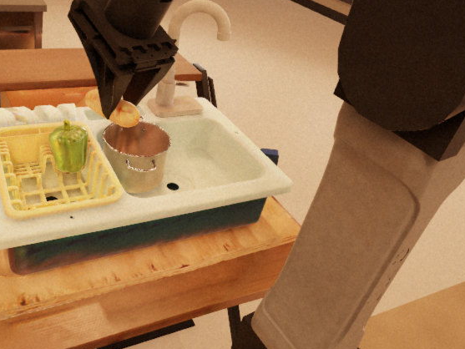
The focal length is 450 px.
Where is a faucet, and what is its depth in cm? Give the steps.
Position in the image: (184, 108)
Edges: (149, 108), (201, 104)
Apparent size = sqrt((201 - 149)^2 + (108 - 104)^2) = 52 px
Actual size: about 8.8 cm
Depth = focal length * actual size / apparent size = 450 * 8.8 / 52 = 76.2 cm
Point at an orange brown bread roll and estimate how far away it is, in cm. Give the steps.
Position in the image: (122, 118)
Edges: (115, 109), (138, 121)
Apparent size = sqrt((138 - 115)^2 + (121 - 109)^2) = 26 px
Actual size: about 2.9 cm
Depth = focal length * actual size / apparent size = 450 * 2.9 / 26 = 50.2 cm
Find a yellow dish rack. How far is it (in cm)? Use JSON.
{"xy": [30, 145], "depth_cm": 61.2}
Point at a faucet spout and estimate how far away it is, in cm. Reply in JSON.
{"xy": [211, 7], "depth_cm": 65.8}
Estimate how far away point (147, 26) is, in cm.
45.0
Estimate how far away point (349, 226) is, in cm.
25.8
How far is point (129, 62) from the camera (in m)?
0.454
